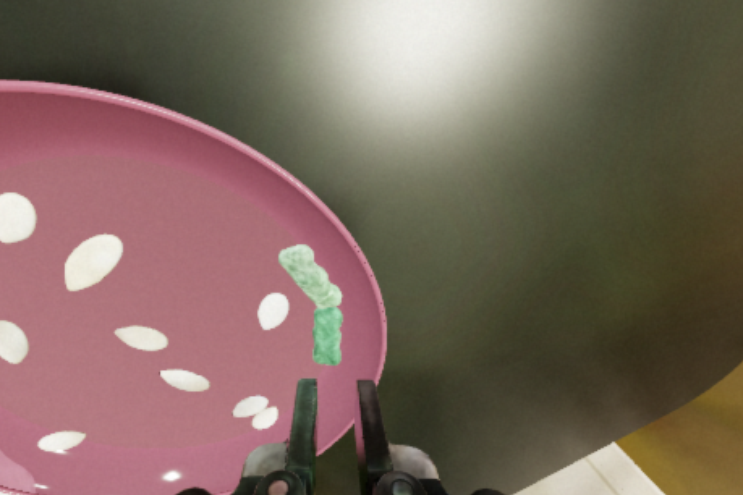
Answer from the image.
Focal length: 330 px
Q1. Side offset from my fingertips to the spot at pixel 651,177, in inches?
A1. Right: 5in

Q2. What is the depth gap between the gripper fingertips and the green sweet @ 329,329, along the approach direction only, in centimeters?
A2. 2cm

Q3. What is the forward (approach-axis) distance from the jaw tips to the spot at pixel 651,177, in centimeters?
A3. 5cm

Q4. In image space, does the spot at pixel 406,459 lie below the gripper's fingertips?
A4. Yes

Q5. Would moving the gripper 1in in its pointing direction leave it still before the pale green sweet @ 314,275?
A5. No

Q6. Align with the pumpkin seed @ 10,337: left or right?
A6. Left

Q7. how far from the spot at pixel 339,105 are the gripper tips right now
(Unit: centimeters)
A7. 10cm

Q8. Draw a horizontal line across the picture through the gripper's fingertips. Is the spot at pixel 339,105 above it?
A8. Yes

